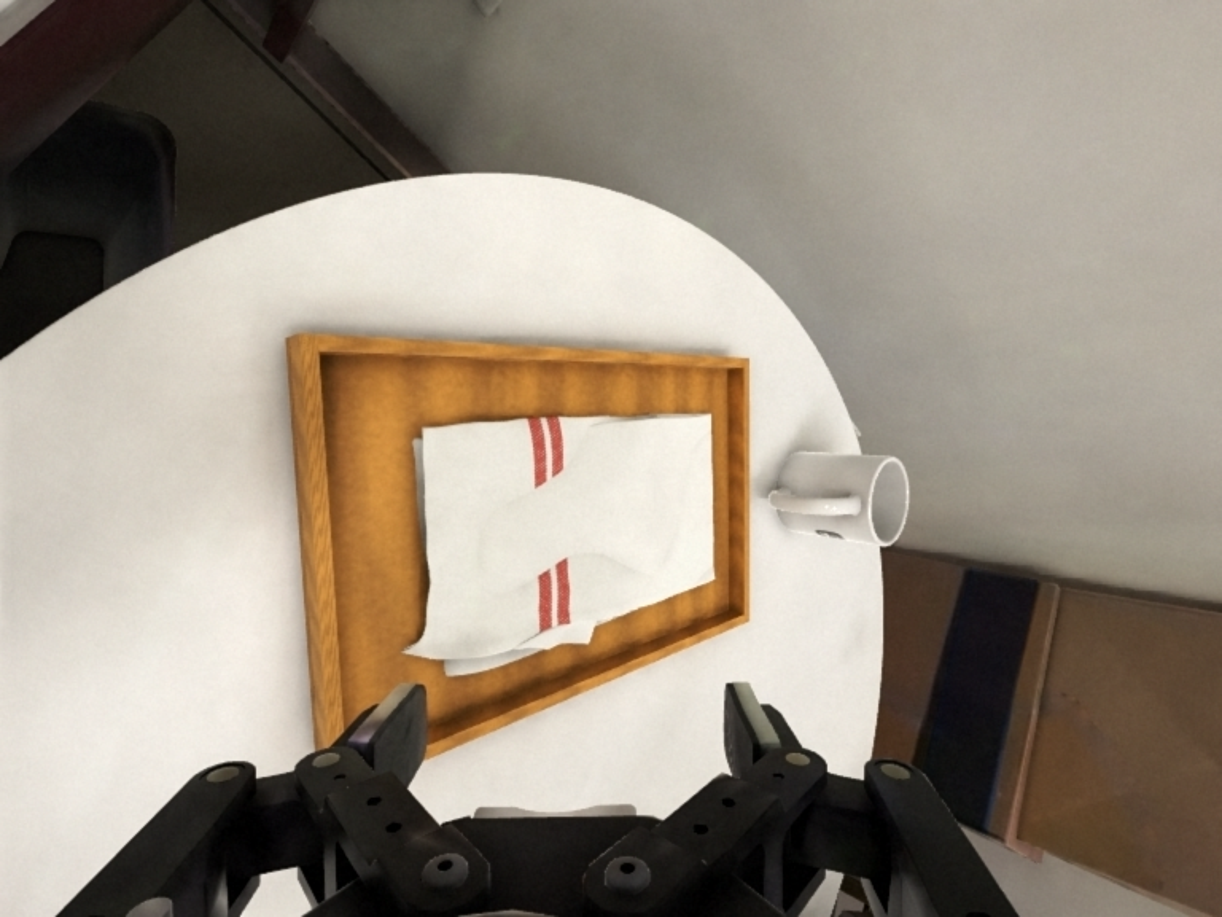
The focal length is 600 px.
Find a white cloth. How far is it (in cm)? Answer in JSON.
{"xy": [619, 519], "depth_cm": 41.9}
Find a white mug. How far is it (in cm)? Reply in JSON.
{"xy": [809, 489], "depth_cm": 55.8}
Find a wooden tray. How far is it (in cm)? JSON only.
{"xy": [377, 347], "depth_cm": 30.2}
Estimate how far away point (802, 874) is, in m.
0.121
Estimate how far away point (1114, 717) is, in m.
1.159
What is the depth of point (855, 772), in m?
0.738
